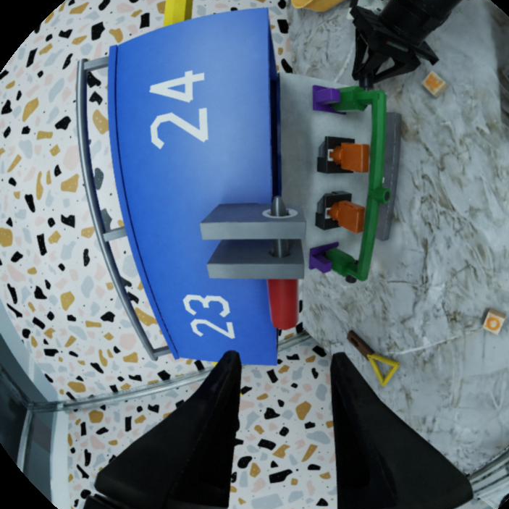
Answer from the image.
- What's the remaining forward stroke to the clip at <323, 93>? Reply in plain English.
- The fingertips would draw even with the clip at <323, 93> after a forward move of 18.6 cm.
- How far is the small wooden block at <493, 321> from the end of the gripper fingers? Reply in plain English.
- From the end effector fingertips to the small wooden block at <493, 321> it is 31.4 cm.
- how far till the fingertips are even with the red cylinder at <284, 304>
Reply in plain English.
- Measured along the approach axis, the fingertips are short of the red cylinder at <284, 304> by 3.1 cm.
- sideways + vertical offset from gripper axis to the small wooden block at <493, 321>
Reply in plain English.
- In the tool frame, pointing the fingers straight at the small wooden block at <493, 321> calls for a shift of 28.6 cm right and 8.9 cm down.
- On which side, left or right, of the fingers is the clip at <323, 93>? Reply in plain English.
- In the photo, the clip at <323, 93> is found to the right of the gripper.
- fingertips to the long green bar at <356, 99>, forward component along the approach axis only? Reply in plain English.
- Depth-wise, along the approach, the long green bar at <356, 99> lies in front of the fingers by 17.8 cm.
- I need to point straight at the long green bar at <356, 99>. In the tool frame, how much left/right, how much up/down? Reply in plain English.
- The sideways and vertical offset from the gripper's axis to the long green bar at <356, 99> is 6.8 cm right and 14.0 cm up.
